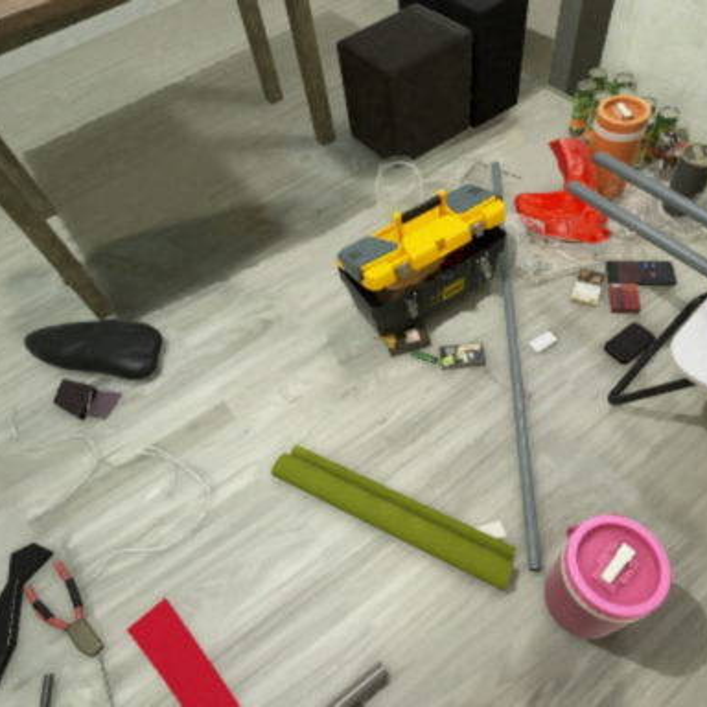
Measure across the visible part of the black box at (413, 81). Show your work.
Actual size ≈ 35.9 cm
Edge pixels: (342, 81), (469, 81)
Size in the image = 469 - 342 = 127 px
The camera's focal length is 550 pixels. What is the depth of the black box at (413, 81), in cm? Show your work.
Distance from the camera = focal length · actual size / size in the image = 550 · 35.9 / 127 = 155.5 cm
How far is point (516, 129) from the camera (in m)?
1.677
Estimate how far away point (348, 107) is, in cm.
164.9
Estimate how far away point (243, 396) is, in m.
1.252
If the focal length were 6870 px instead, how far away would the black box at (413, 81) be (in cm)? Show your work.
Distance from the camera = focal length · actual size / size in the image = 6870 · 35.9 / 127 = 1942.0 cm
